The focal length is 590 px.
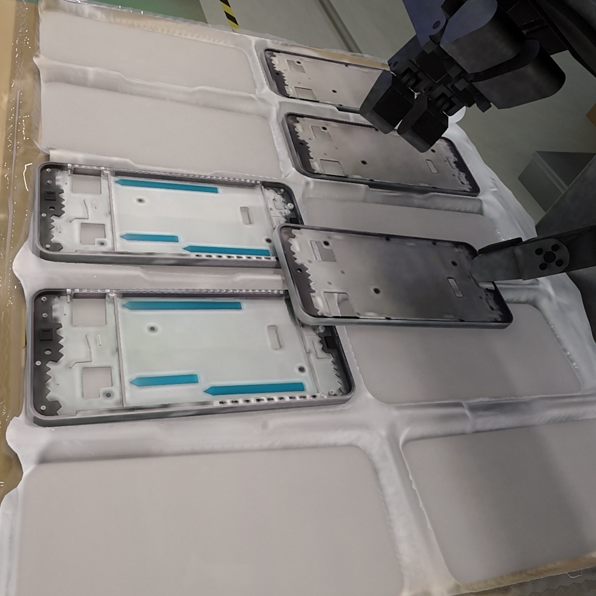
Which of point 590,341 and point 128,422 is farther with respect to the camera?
point 590,341

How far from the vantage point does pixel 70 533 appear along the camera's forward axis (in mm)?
245

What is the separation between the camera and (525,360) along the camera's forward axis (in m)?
0.405

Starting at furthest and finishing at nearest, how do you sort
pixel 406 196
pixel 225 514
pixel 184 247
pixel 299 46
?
pixel 299 46
pixel 406 196
pixel 184 247
pixel 225 514

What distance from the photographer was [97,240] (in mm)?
342

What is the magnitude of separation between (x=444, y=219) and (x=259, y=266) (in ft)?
0.589

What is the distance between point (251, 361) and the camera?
326 mm

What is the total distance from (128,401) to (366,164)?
0.283 meters

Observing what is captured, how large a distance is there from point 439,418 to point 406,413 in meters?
0.021

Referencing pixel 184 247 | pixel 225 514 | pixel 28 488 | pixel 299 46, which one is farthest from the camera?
pixel 299 46

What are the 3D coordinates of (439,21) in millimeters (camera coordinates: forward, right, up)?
(256, 61, 120)

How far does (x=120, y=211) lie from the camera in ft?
1.188

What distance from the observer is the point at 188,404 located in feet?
0.961

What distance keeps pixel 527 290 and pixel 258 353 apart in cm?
22.8

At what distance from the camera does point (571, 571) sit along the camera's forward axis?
304 mm

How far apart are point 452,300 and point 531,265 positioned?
91 mm

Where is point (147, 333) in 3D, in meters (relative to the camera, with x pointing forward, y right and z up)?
(0.315, -0.081, -0.019)

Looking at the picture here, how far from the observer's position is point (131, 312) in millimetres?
320

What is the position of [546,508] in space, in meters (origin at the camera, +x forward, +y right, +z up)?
(0.333, 0.139, -0.118)

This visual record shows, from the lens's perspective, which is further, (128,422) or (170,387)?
(170,387)

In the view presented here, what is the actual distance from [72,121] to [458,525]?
0.349 metres

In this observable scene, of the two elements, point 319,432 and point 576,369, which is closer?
point 319,432

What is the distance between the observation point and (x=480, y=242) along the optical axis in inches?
18.60
